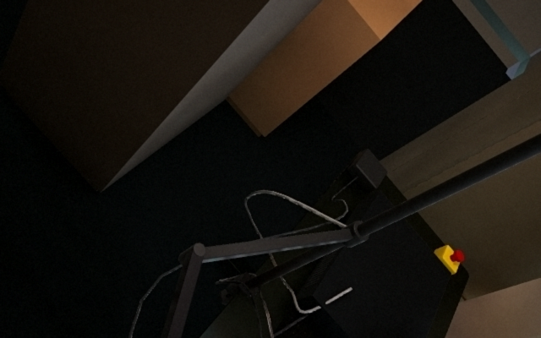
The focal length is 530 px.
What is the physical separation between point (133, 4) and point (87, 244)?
96.6 cm

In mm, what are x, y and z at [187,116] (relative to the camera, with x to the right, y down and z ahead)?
(-326, -207, 2086)

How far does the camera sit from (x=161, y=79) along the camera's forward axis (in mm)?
1608

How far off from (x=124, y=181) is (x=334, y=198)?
1005 millimetres

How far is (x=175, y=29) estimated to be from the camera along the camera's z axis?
1.48m

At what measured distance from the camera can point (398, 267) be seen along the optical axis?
1546 mm

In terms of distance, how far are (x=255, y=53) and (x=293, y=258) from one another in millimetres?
1056

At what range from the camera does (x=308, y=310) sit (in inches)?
51.61

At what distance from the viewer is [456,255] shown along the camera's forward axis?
5.688 ft

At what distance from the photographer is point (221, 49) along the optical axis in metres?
1.44

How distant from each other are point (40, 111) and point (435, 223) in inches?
62.97

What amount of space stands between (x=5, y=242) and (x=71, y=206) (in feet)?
0.90

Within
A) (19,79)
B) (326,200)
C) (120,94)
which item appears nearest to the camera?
(326,200)

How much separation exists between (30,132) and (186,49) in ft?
3.10

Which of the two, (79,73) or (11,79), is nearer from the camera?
(79,73)

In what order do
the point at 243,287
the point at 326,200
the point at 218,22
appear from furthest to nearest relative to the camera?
the point at 326,200, the point at 218,22, the point at 243,287

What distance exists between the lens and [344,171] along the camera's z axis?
1.74m

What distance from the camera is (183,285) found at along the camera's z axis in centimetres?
74.7

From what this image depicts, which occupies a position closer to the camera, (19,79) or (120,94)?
(120,94)

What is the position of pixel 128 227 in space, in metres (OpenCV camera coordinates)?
(-0.577, 0.238, 2.160)

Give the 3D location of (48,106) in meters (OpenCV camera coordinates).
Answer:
(-0.822, -0.230, 1.975)

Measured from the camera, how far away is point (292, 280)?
1413mm

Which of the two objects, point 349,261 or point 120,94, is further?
point 120,94
